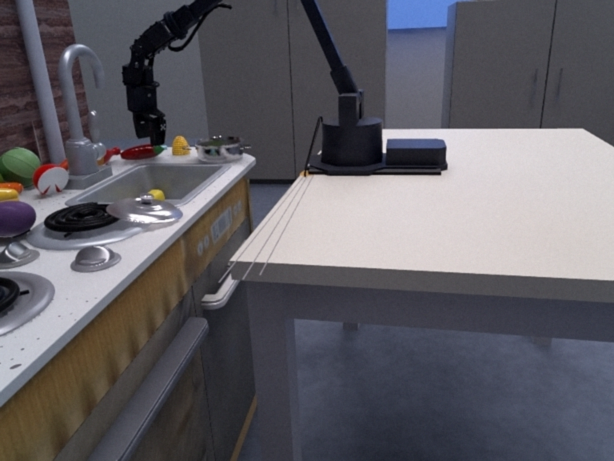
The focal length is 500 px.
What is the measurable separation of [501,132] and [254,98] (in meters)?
1.623

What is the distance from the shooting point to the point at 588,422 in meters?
0.998

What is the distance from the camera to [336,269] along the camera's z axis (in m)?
0.493

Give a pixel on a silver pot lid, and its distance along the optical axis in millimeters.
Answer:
(151, 213), 644 millimeters

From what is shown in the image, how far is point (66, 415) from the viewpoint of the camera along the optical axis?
43.6cm

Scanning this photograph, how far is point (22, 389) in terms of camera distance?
383 mm

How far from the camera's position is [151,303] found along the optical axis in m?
0.589

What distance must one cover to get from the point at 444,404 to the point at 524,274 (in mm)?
690

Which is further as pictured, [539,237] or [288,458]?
[288,458]

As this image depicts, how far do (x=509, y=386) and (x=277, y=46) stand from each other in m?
1.861

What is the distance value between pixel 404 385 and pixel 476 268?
0.720 m

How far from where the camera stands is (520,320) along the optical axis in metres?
0.490

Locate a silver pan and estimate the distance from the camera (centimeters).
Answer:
[224, 151], 97.0 centimeters

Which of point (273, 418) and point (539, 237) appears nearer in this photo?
point (539, 237)

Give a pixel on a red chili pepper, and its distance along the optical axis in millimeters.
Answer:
(140, 154), 1010 millimeters

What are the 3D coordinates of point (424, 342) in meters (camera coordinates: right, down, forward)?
(0.298, 0.282, 1.277)

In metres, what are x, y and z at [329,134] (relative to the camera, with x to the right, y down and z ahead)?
(0.037, -0.156, 0.822)

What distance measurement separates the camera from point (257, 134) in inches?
100.93

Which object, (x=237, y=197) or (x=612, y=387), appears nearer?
(x=237, y=197)

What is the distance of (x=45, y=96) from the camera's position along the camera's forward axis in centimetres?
94.3
